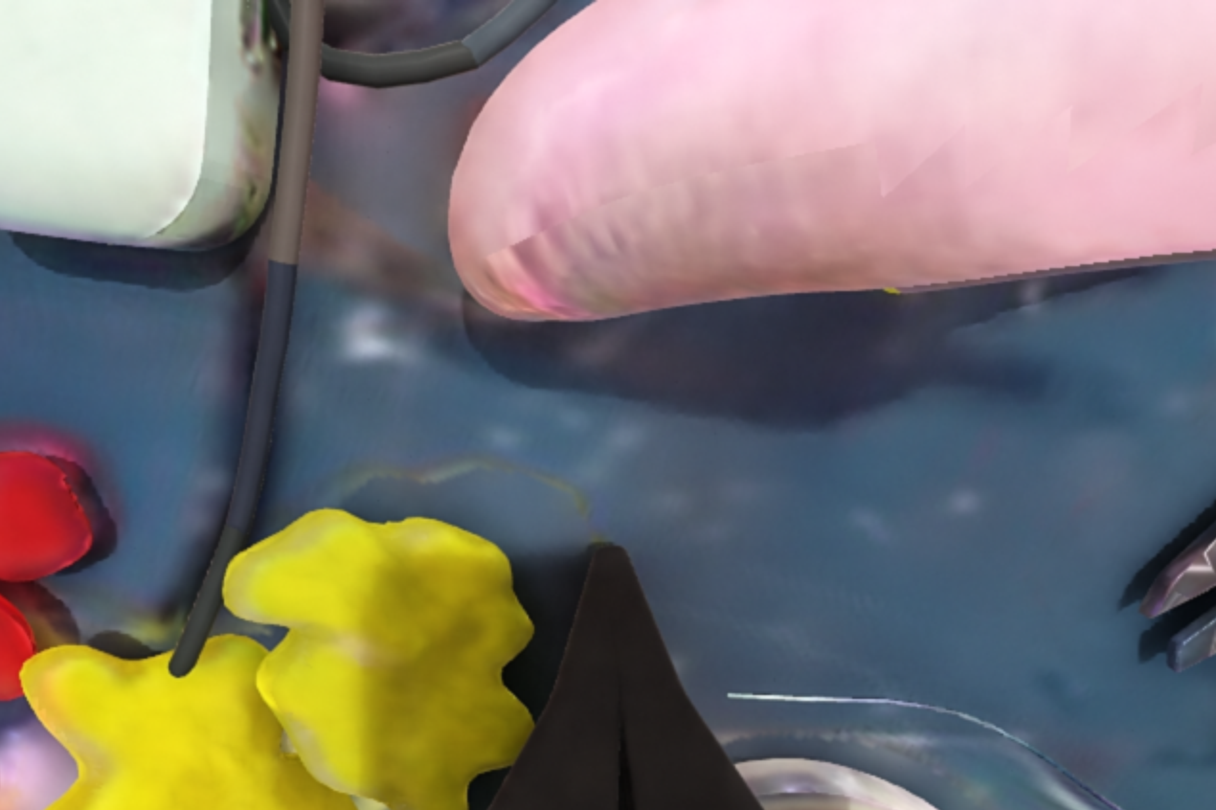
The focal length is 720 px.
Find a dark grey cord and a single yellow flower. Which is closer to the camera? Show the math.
Dark grey cord: pixel (315, 62), depth ≈ 9.7 cm
Single yellow flower: pixel (418, 717), depth ≈ 11.8 cm
Compare the depths: 9.7 < 11.8
Closer: dark grey cord
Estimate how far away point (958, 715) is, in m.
0.12
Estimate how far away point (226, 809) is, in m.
0.12
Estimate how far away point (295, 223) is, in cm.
10.3
